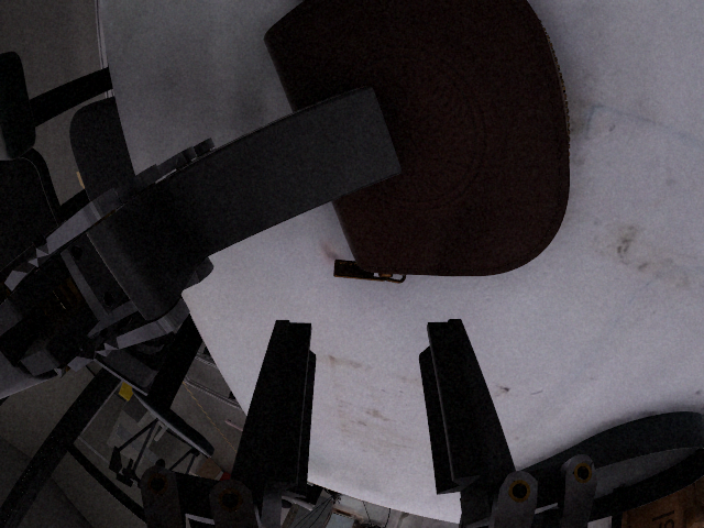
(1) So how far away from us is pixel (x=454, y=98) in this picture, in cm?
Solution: 7.9
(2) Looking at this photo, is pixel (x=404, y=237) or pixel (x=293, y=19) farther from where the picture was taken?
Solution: pixel (x=404, y=237)
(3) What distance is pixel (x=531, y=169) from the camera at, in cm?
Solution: 8.3
